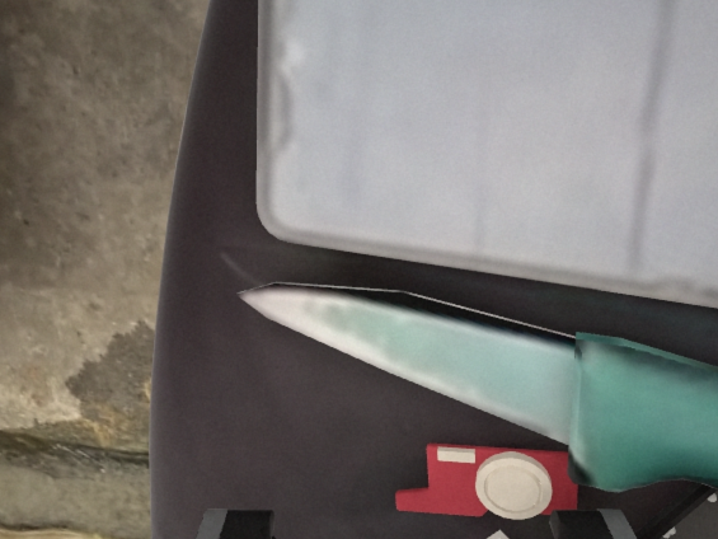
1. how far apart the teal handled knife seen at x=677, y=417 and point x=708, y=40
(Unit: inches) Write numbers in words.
three inches
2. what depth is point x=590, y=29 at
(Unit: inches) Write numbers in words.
four inches
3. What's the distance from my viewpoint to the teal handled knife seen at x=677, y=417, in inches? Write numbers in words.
five inches
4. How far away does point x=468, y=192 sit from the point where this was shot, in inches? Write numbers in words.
five inches
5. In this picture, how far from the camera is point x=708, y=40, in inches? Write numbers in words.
four inches
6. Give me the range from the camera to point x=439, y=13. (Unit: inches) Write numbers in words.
four inches
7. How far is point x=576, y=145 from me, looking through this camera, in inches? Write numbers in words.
four inches
